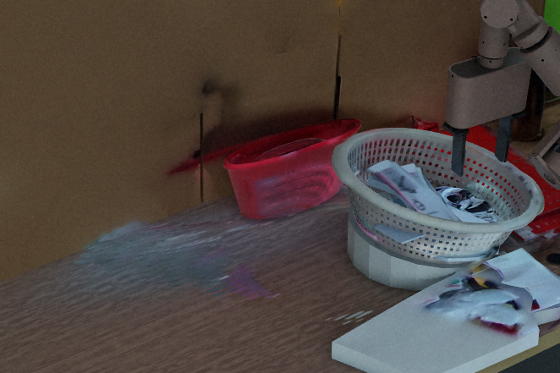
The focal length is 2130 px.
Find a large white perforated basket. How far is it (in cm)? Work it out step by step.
Position in the image: (342, 167)
Opposite edges: (331, 164), (521, 227)
Apparent size = √((521 − 331)² + (227 − 164)²) = 200 px
True size ≈ 32.5 cm
Depth = focal length × true size ÷ apparent size = 2130 × 32.5 ÷ 200 = 346.1 cm
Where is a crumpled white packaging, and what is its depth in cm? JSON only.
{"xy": [488, 290], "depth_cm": 344.7}
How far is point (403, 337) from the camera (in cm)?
333.9
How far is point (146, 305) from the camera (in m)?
3.47
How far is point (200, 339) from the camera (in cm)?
339.3
